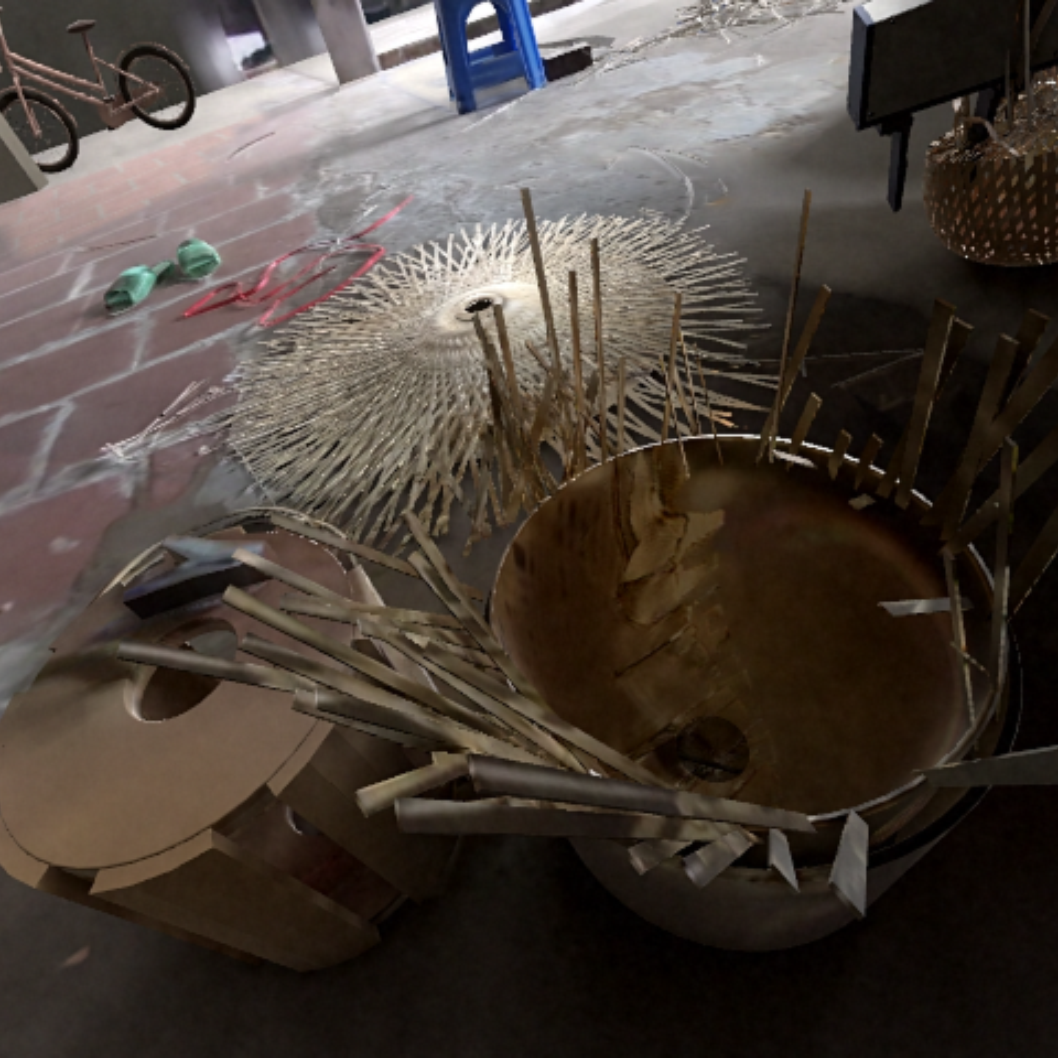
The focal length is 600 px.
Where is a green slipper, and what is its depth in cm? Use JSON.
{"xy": [126, 287], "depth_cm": 126.7}
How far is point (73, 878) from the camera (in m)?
0.244
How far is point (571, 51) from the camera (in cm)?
177.2
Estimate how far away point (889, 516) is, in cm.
27.5
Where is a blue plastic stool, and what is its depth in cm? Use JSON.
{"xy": [521, 51], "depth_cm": 172.1}
